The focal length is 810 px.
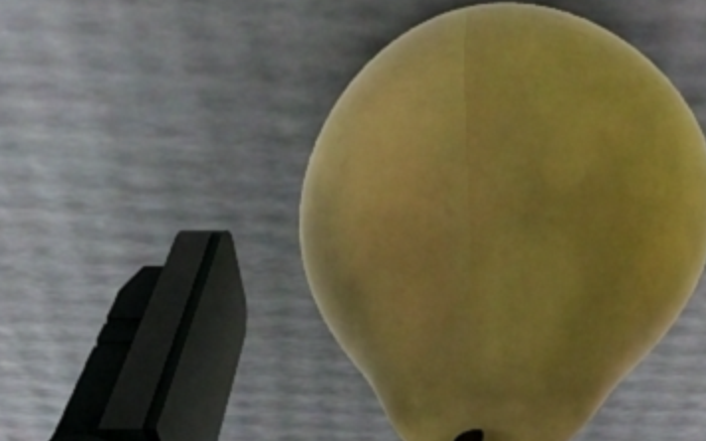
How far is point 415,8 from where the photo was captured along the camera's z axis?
0.16 metres

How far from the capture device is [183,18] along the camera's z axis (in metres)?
0.17

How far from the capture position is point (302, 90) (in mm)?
173

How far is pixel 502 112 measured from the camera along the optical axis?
0.368ft

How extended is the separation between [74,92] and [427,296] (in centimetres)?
10.6

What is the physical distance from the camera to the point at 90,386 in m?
0.11

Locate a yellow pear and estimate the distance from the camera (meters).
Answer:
[492,181], 0.109 meters

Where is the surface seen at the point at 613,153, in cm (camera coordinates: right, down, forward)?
(3.7, -0.9, 11.2)

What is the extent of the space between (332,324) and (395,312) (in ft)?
0.07

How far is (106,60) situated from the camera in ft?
0.57

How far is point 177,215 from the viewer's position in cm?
19.9

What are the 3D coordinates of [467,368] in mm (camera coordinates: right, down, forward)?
(15, 19, 103)

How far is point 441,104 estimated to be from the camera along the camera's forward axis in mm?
116

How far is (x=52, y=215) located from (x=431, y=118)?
12.1cm

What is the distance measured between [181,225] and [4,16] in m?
0.06
